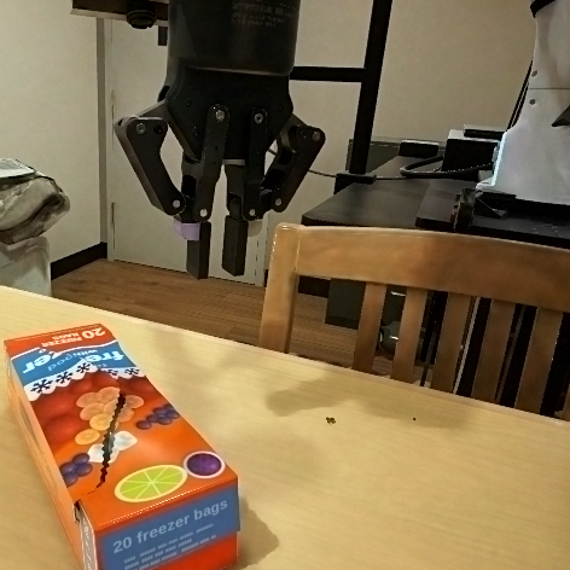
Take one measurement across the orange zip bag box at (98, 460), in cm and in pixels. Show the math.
True size ≈ 9.5 cm
Endpoints: (44, 484), (188, 423)
Size in pixels = √((188 - 44)² + (484 - 423)²) = 156 px
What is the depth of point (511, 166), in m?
0.744
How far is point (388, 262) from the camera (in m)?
0.612
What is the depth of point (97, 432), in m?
0.296
